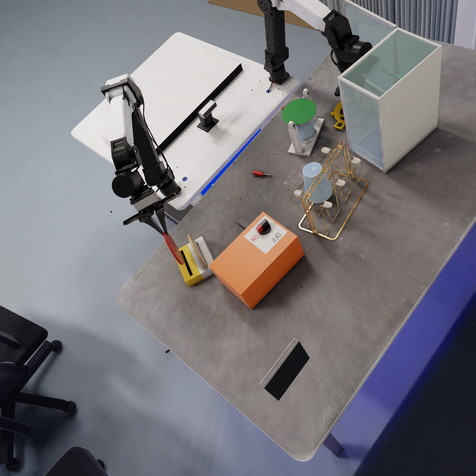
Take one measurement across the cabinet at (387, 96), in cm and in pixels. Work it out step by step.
True size ≈ 41.6 cm
Edge pixels: (383, 172), (392, 22)
Size in pixels = √((392 - 383)² + (172 - 22)²) = 150 px
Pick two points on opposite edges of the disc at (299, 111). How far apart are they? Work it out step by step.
True size ≈ 11.1 cm
Edge pixels: (281, 116), (316, 108)
Size in pixels = √((316 - 281)² + (116 - 108)²) = 36 px
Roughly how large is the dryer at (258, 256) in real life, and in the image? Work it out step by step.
True size ≈ 23.4 cm
Edge pixels: (228, 289), (286, 228)
Size in pixels = √((286 - 228)² + (289 - 228)²) = 84 px
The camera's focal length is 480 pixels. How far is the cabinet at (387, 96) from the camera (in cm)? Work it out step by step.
Distance = focal length × true size / size in pixels = 480 × 41.6 / 150 = 133.1 cm
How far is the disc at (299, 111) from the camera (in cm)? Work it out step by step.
Distance = focal length × true size / size in pixels = 480 × 11.1 / 36 = 148.0 cm
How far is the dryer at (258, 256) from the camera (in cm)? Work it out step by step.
Distance = focal length × true size / size in pixels = 480 × 23.4 / 84 = 133.7 cm
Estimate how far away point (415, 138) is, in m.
1.435
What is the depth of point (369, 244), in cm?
134.6
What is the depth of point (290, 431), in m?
1.158
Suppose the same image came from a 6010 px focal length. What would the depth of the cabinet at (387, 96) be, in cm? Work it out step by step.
Distance = focal length × true size / size in pixels = 6010 × 41.6 / 150 = 1666.8 cm
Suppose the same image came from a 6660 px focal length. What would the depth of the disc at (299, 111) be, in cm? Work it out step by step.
Distance = focal length × true size / size in pixels = 6660 × 11.1 / 36 = 2053.5 cm
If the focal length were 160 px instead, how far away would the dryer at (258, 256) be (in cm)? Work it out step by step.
Distance = focal length × true size / size in pixels = 160 × 23.4 / 84 = 44.6 cm
